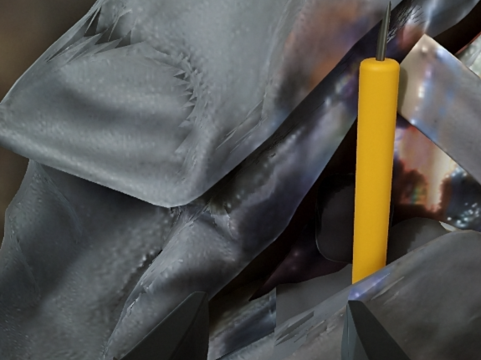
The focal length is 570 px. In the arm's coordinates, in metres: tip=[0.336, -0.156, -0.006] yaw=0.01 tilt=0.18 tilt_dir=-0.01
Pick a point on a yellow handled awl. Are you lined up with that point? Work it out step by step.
Yellow handled awl: at (374, 172)
Where the gripper would land: (245, 167)
Error right in the image ≈ 0.039 m
Error up in the image ≈ 0.002 m
Image right, in the arm's axes = (cos(yaw), sin(yaw)) = (cos(0.01), sin(0.01)) = (1.000, 0.010)
Image up, in the arm's axes = (-sin(yaw), cos(yaw)) = (-0.010, 1.000)
Move = error right × image right + error up × image up = 0.039 × (1.000, 0.010) + 0.002 × (-0.010, 1.000) = (0.039, 0.002) m
Target = tip + move = (0.336, -0.156) + (0.039, 0.002) = (0.375, -0.154) m
Length of the move = √(0.039² + 0.002²) = 0.039 m
Lined up (within 0.02 m)? 0.039 ≥ 0.02, so no
